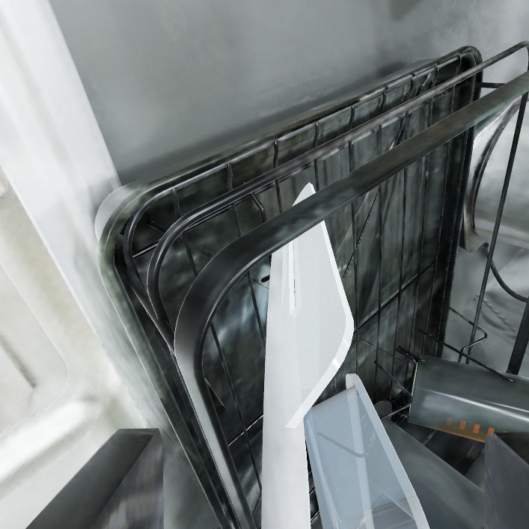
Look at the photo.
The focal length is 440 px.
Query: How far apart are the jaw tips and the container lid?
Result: 27 mm
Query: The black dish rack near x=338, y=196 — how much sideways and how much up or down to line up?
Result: right by 8 mm / up by 51 mm
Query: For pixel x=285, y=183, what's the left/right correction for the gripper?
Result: left by 7 mm
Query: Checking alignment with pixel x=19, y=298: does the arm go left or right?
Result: left
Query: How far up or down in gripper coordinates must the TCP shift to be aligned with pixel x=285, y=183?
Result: up by 74 mm
